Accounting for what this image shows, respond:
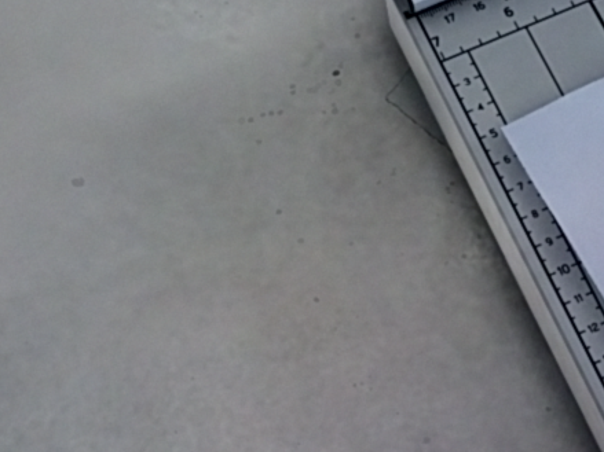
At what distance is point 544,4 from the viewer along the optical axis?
1.601ft

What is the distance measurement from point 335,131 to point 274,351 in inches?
3.14

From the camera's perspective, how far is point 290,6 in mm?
540

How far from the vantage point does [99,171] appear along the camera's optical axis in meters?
0.52

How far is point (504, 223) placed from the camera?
460 mm

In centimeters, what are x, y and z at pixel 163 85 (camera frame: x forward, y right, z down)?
(53.4, -4.8, -4.8)

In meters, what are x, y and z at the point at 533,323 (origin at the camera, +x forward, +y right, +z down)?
(0.482, 0.073, 0.031)

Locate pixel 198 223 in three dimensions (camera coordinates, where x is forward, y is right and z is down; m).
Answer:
(0.511, -0.034, -0.001)

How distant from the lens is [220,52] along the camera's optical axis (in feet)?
1.76

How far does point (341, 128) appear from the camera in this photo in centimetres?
51.8

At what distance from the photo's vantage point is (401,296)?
49.1 cm

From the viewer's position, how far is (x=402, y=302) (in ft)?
1.61

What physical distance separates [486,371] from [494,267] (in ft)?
0.12

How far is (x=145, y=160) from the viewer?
0.52 m

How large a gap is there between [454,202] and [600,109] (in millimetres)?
61
